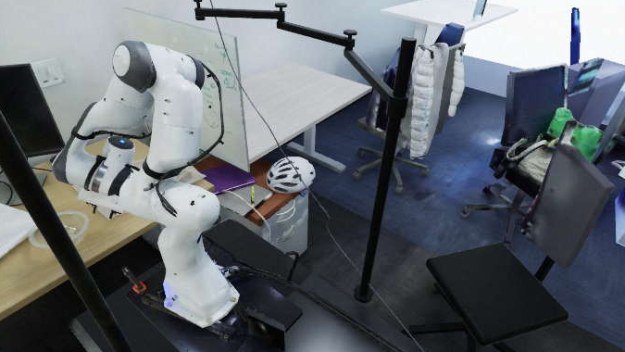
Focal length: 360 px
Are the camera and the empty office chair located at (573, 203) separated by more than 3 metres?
no
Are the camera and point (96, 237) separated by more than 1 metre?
yes
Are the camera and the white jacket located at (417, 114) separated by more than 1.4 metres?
yes
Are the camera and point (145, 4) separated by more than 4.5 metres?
no
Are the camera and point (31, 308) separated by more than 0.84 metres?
yes
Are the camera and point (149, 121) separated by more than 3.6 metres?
no
